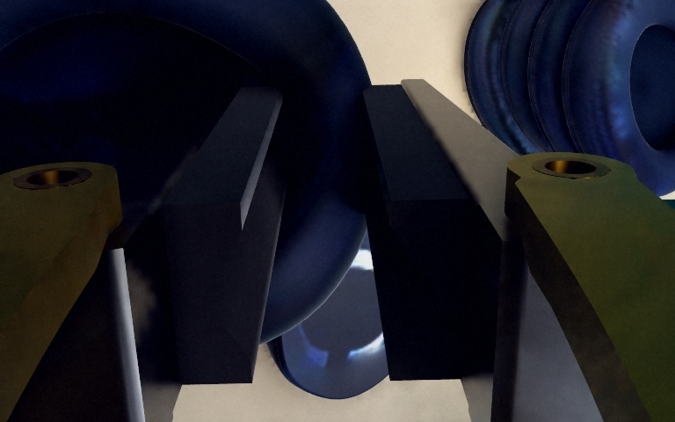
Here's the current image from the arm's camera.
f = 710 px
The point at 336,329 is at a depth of 325 mm.
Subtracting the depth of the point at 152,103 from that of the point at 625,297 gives -100 mm.
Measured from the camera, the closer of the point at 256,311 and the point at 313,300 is the point at 256,311.
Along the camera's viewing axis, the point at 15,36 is 122 mm out.
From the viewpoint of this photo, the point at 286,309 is 119 mm away.
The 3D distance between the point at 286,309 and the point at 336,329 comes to 209 mm.
